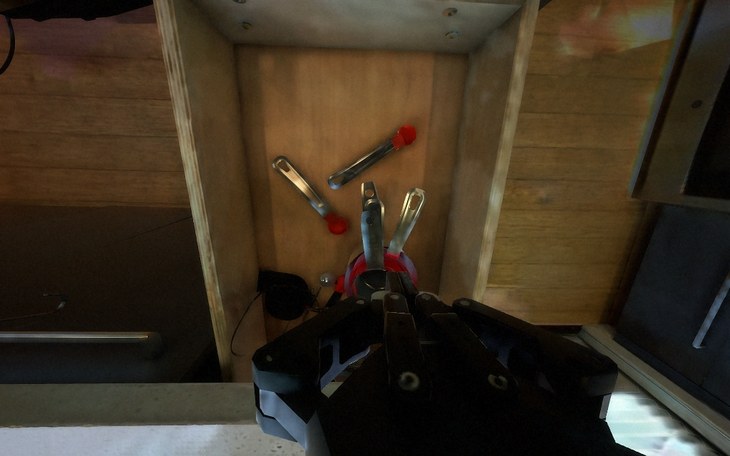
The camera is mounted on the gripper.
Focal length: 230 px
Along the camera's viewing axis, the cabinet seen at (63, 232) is 623mm out.
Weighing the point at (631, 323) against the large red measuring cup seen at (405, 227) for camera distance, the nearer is the large red measuring cup seen at (405, 227).
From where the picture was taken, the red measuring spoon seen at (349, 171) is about 267mm away.
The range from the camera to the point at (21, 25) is 837mm.
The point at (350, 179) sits 271mm from the camera.
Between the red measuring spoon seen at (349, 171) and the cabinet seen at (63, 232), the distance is 865mm.
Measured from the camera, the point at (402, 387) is 64mm away.
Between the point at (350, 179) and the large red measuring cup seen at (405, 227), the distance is 86mm.
